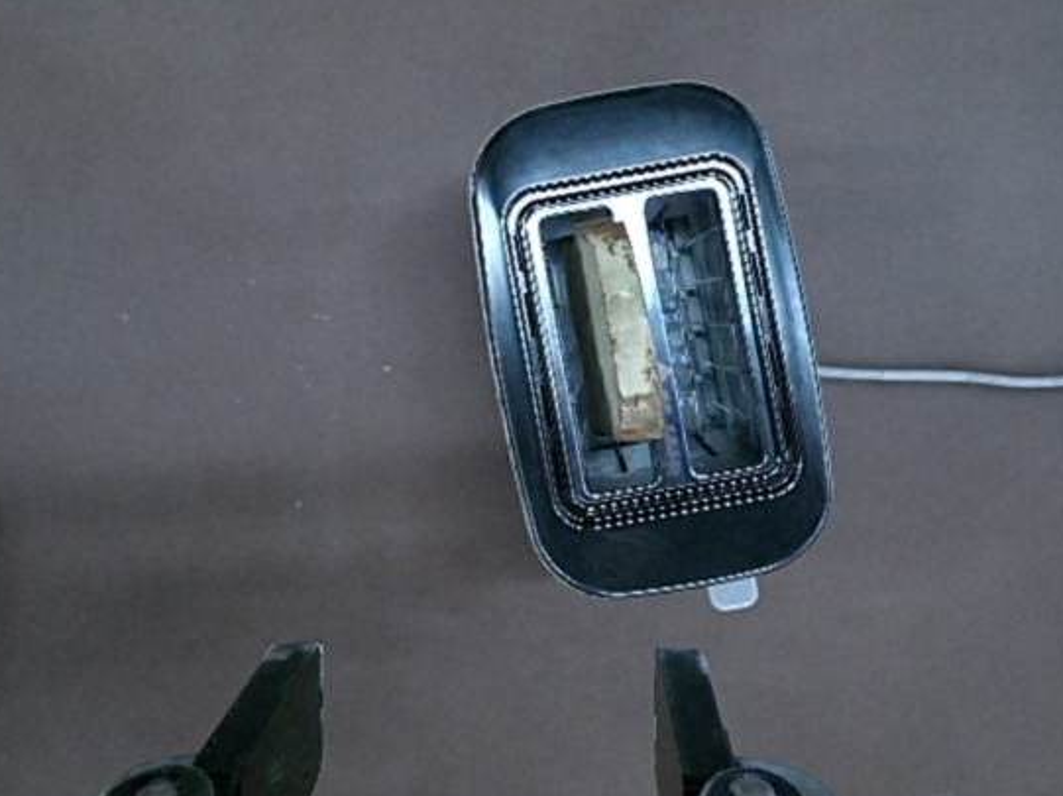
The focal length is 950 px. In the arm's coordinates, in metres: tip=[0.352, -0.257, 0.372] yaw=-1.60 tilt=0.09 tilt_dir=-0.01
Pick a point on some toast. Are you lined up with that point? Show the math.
Toast: pixel (627, 390)
Where the gripper would land: (547, 444)
Error right in the image ~ 0.038 m
Error up in the image ~ 0.029 m
Image right, in the arm's axes = (cos(yaw), sin(yaw)) = (cos(-1.60), sin(-1.60)) = (-0.029, -1.000)
Image up, in the arm's axes = (-sin(yaw), cos(yaw)) = (1.000, -0.029)
Move = error right * image right + error up * image up = 0.038 * (-0.029, -1.000) + 0.029 * (1.000, -0.029) = (0.028, -0.039) m
Goal = tip + move = (0.352, -0.257) + (0.028, -0.039) = (0.380, -0.296) m
Distance to move = sqrt(0.028**2 + (-0.039)**2) = 0.048 m
Lined up (within 0.02 m)? 0.048 >= 0.02, so no
